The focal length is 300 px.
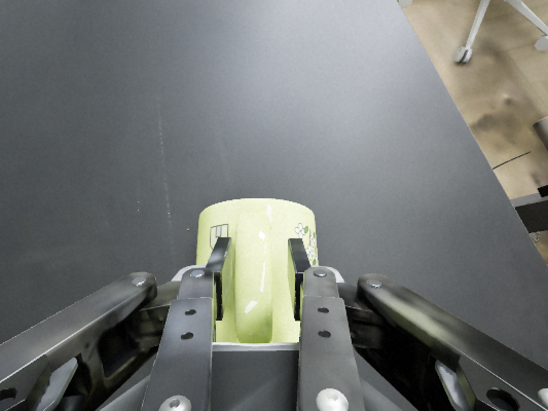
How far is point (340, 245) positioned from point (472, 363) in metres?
0.19

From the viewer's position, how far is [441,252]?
264mm

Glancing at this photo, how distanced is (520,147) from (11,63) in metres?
1.51

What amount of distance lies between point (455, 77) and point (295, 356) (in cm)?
154.3

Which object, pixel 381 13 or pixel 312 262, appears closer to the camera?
pixel 312 262

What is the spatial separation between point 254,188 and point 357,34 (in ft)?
0.71

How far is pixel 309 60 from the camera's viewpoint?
32.7cm

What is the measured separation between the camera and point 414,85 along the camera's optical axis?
32.0 centimetres

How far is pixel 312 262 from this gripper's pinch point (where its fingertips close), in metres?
0.05

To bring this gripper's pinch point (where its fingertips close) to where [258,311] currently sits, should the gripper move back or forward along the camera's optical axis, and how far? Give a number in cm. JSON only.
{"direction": "back", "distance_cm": 2.4}

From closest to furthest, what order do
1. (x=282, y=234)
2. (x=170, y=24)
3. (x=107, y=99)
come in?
(x=282, y=234), (x=107, y=99), (x=170, y=24)

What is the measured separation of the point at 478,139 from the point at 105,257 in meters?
1.36

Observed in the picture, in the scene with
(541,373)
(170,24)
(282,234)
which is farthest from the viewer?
(170,24)

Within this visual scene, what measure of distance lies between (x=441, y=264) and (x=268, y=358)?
234mm

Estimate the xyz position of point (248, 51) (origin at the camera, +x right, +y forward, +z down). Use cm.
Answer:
(-2.8, 32.8, -16.7)

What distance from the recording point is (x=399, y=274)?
256mm

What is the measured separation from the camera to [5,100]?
0.30m

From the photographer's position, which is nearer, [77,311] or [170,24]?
[77,311]

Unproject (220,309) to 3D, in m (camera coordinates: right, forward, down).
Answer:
(-0.021, 0.118, 0.041)

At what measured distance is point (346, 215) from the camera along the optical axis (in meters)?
0.27

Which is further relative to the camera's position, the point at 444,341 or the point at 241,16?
the point at 241,16

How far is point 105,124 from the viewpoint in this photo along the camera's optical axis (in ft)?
0.96

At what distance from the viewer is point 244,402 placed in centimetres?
6.1

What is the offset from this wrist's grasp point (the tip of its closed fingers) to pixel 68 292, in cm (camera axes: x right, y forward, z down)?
(-16.0, 8.7, 4.5)

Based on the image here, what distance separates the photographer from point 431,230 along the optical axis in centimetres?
27.0

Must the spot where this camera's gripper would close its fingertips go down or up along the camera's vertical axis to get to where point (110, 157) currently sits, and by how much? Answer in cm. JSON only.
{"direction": "up", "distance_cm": 7.1}

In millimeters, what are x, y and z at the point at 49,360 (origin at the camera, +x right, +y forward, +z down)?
(-53, 70, 37)
